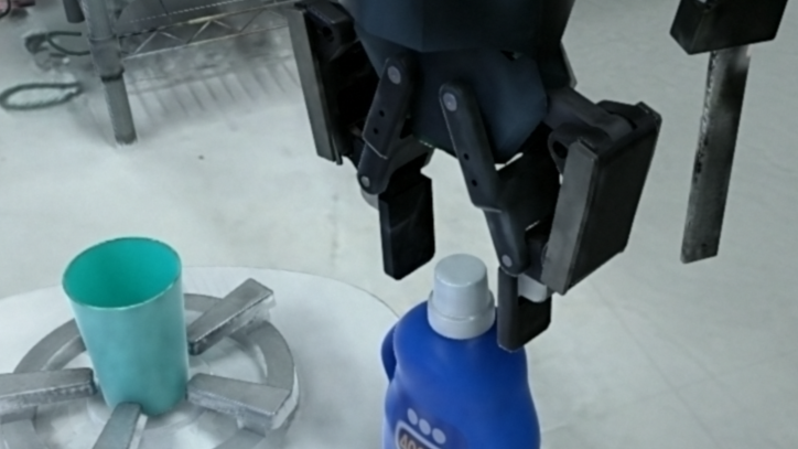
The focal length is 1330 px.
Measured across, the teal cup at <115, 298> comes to 4.3cm.
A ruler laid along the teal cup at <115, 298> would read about 7.1cm.
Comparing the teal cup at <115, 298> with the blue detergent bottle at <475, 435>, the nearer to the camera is the blue detergent bottle.
